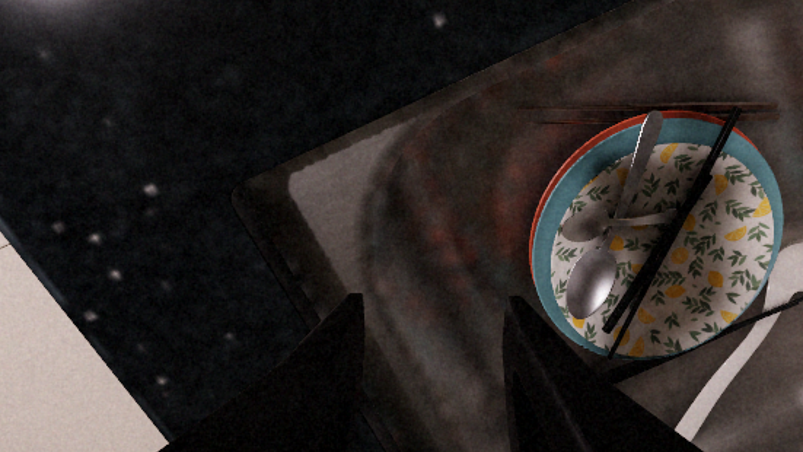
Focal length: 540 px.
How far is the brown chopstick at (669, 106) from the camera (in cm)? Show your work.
Real size ≈ 19.1 cm
Opposite edges: (558, 106), (778, 106)
Apparent size = 778 − 558 = 220 px
Distance from the camera = focal length × real size ÷ apparent size = 540 × 19.1 ÷ 220 = 46.9 cm
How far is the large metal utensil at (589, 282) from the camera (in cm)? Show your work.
Real size ≈ 8.9 cm
Opposite edges: (573, 316), (618, 226)
Apparent size = √((618 − 573)² + (316 − 226)²) = 101 px
Distance from the camera = focal length × real size ÷ apparent size = 540 × 8.9 ÷ 101 = 47.6 cm
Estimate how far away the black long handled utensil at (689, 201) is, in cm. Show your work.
Real size ≈ 23.8 cm
Opposite edges: (609, 358), (738, 108)
Apparent size = √((738 − 609)² + (358 − 108)²) = 281 px
Distance from the camera = focal length × real size ÷ apparent size = 540 × 23.8 ÷ 281 = 45.7 cm
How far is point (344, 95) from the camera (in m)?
0.19
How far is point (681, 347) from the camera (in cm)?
49.0
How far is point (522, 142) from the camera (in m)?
0.46
